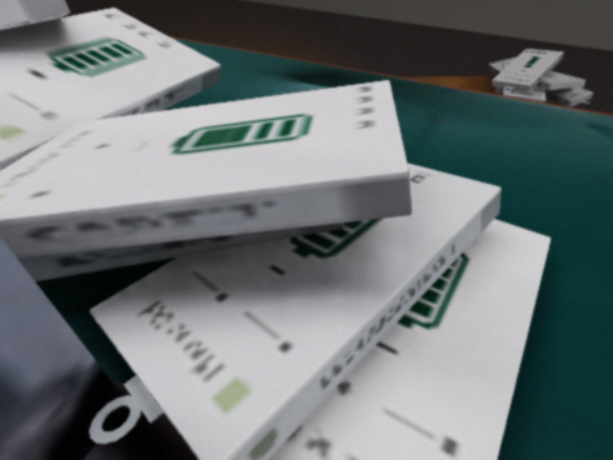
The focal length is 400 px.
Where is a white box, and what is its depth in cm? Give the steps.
Location: (552, 84)
Opposite edges: (540, 80), (585, 80)
Span in pixels = 585 - 540 = 45 px
True span ≈ 8.4 cm
Distance = focal length * true span / span in pixels = 400 * 8.4 / 45 = 74.7 cm
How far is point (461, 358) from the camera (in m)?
0.12
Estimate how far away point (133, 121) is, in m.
0.16
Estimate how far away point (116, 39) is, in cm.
22.5
